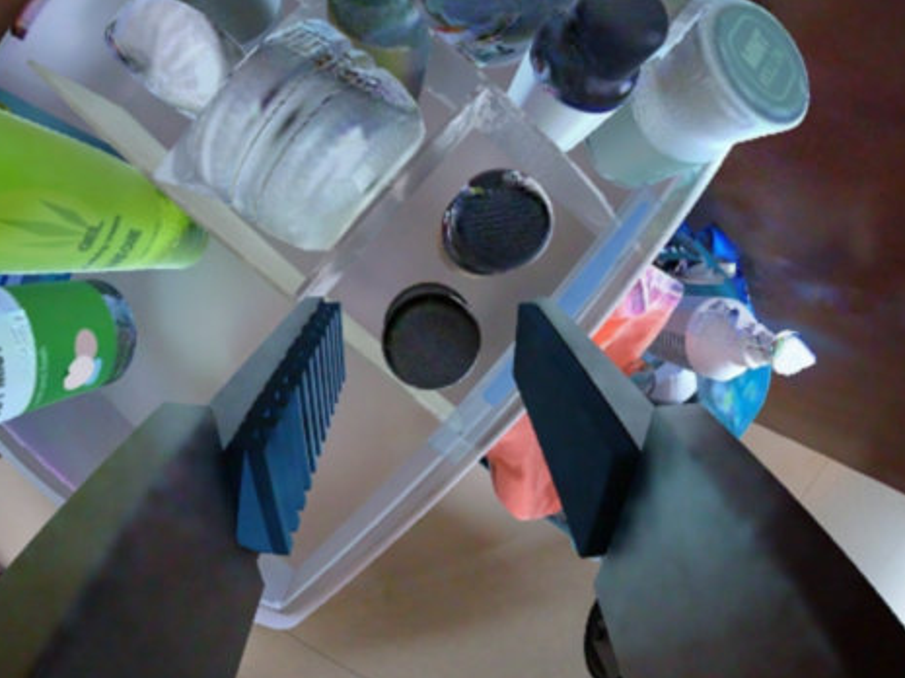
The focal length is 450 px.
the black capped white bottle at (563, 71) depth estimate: 3 inches
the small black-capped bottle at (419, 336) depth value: 3 inches
